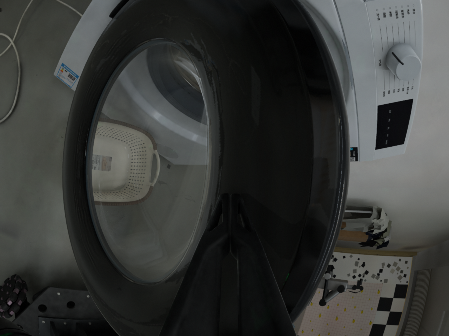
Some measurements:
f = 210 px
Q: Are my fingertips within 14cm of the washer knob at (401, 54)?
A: no
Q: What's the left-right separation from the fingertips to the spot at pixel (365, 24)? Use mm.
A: Maybe 173mm to the right.
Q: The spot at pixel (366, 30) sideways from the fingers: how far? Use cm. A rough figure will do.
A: Roughly 18cm to the right for the spot at pixel (366, 30).
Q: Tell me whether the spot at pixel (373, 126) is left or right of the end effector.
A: Looks like right.
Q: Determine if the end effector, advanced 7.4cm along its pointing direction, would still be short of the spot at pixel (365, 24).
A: yes
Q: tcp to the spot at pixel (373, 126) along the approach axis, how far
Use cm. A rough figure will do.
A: That'd be 27cm.
